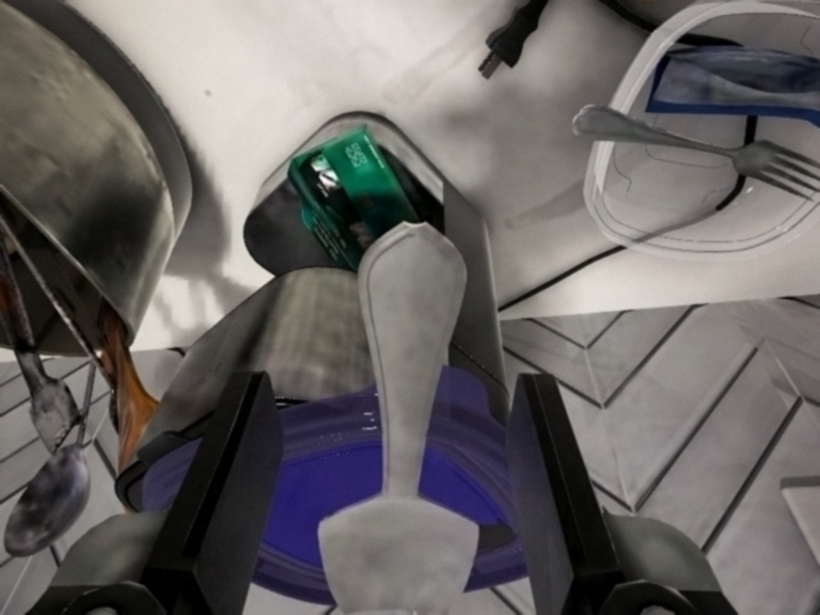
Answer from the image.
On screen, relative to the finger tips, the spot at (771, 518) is lower.
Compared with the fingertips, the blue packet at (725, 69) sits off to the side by 19.5 centimeters to the right.
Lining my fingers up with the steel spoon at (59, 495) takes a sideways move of 23.1 centimeters to the left.
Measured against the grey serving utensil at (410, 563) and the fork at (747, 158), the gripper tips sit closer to the grey serving utensil.
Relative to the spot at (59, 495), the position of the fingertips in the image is higher.
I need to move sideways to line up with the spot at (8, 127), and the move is 18.4 centimeters to the left.
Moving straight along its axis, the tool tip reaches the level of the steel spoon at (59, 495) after 14.2 centimeters.
